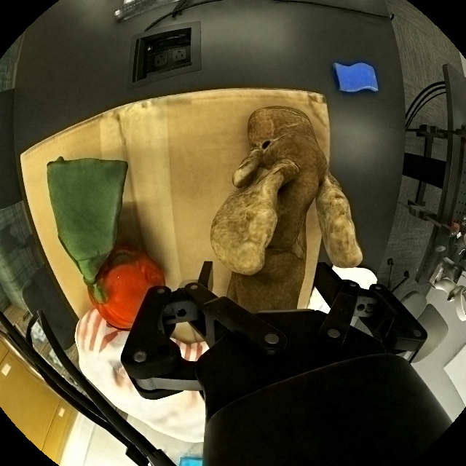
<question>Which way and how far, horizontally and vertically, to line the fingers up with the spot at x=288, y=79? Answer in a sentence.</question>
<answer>I'd say 0.091 m right and 0.296 m up.</answer>
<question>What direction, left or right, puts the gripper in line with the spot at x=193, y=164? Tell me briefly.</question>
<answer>Going by the photo, left.</answer>
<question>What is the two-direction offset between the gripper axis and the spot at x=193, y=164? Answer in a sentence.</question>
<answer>Move 0.059 m left and 0.086 m up.</answer>
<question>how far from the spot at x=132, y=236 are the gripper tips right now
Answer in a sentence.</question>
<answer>I'd put it at 0.129 m.</answer>
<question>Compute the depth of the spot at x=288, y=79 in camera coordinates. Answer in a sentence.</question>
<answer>The depth is 0.324 m.</answer>
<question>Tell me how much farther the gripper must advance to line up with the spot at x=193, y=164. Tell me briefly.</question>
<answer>Still 0.010 m.</answer>
